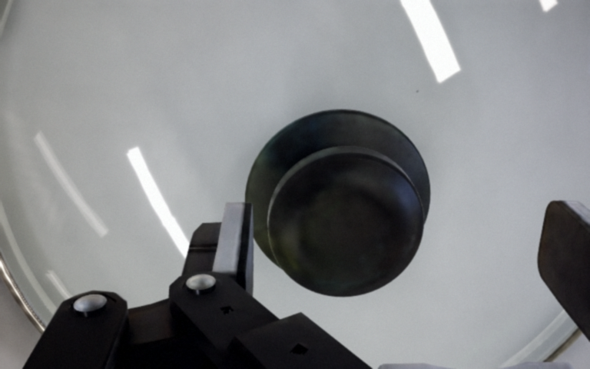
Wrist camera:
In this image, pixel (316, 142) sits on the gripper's left.
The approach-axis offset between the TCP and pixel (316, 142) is 0.03 metres.
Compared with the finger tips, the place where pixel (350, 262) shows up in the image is lower.
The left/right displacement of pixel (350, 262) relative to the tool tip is 0.01 metres to the left.
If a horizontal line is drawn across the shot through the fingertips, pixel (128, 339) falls below it.
